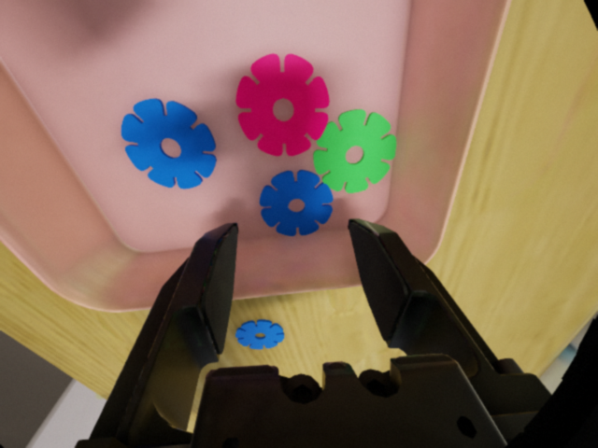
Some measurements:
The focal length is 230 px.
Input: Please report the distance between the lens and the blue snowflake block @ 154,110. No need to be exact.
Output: 10 centimetres
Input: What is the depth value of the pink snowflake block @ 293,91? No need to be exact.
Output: 10 centimetres
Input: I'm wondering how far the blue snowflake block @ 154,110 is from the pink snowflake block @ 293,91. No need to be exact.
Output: 6 centimetres
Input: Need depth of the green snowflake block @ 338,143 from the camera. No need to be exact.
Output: 11 centimetres
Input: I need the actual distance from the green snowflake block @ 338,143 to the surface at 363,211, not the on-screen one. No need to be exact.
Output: 4 centimetres
